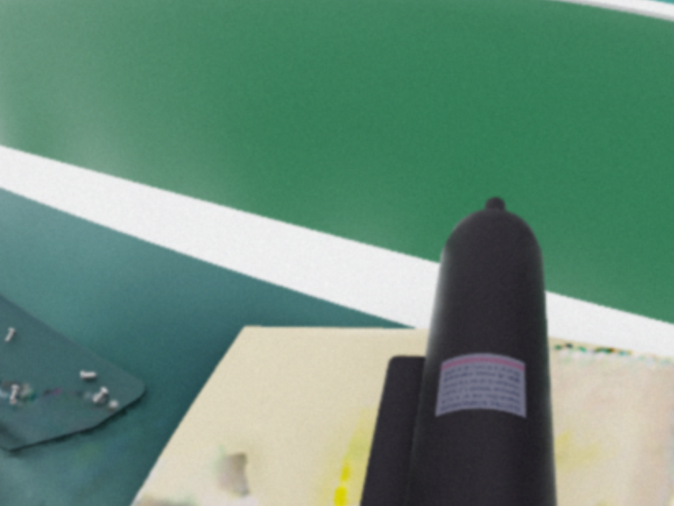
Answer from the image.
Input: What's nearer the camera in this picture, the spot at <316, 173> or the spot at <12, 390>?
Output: The spot at <12, 390>
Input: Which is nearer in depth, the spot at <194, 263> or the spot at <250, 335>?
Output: The spot at <250, 335>
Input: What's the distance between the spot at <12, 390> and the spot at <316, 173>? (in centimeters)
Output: 20.0 cm
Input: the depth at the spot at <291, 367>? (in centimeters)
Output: 23.8 cm
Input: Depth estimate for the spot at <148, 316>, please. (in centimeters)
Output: 28.3 cm
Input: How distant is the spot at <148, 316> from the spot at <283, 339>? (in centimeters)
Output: 7.5 cm
